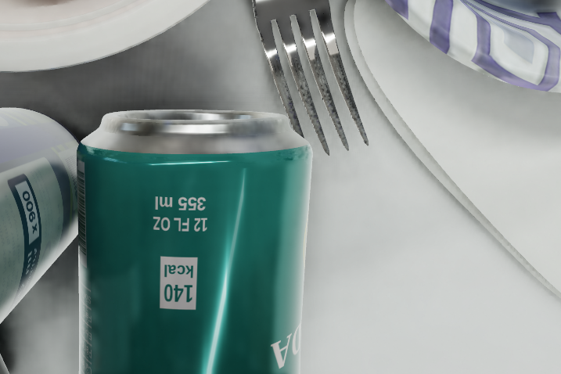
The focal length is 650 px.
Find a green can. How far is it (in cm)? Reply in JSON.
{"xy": [221, 297], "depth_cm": 15.4}
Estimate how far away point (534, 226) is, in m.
0.21
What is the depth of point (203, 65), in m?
0.21
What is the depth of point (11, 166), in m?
0.13
